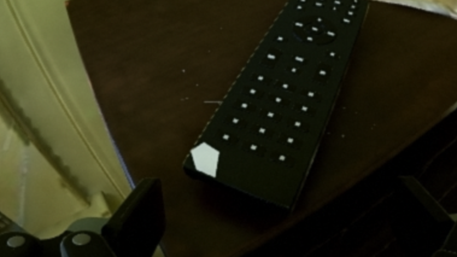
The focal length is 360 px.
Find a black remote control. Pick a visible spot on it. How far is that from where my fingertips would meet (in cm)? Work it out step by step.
Where the fingertips would meet: pixel (277, 191), depth ≈ 13.7 cm
Black remote control: pixel (271, 91), depth ≈ 17.7 cm
Forward = object depth - fingertip depth = 17.7 - 13.7 = 4.0 cm
Right of the fingertips ≈ -0.2 cm
Down from the fingertips ≈ -4.1 cm
Straight-line distance = √(forward² + right² + down²) = √(4.0² + (-0.2)² + (-4.1)²) = 5.7 cm
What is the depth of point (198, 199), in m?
0.166
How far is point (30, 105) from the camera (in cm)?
35.9
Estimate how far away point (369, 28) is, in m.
0.250
